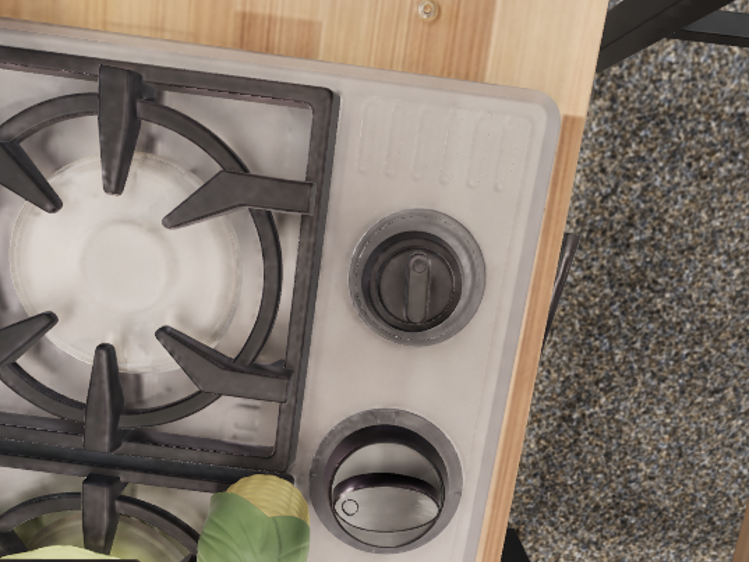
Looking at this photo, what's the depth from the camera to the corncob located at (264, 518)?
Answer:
The corncob located at (264, 518) sits about 202 mm away.
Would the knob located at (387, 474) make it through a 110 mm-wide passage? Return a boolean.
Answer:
true
